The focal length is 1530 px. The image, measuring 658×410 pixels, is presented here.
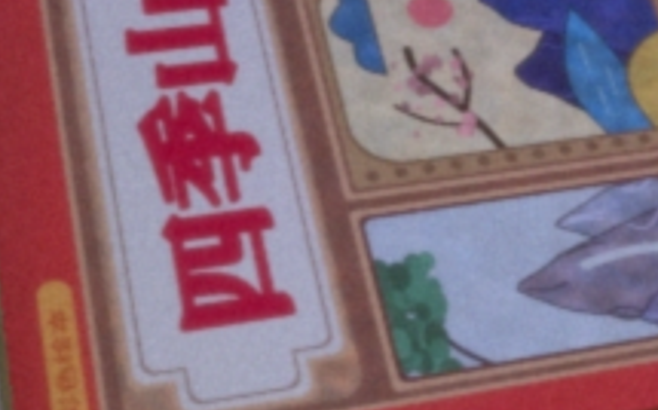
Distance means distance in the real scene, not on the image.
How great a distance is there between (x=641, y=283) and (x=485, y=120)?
0.134ft

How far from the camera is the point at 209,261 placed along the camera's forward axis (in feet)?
0.833

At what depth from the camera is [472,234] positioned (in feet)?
0.851

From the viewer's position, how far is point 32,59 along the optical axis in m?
0.272

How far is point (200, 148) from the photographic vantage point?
0.265 meters

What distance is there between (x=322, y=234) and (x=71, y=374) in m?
0.047

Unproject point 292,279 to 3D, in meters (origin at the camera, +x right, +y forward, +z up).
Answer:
(-0.006, 0.253, -0.012)

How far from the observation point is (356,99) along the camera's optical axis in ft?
0.894

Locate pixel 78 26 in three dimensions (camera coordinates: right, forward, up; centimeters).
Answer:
(-4.5, 27.7, 3.2)

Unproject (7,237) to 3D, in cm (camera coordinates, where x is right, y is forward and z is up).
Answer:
(-5.2, 25.4, -0.5)

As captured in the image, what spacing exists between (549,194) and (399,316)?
36mm

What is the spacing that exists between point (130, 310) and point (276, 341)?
2.4 centimetres

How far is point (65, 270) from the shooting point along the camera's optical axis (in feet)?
0.825

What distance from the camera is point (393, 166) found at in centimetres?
26.6

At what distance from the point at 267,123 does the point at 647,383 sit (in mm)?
79

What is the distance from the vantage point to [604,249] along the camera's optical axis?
0.850 ft

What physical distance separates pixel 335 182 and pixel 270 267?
20mm

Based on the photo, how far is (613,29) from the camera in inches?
11.21
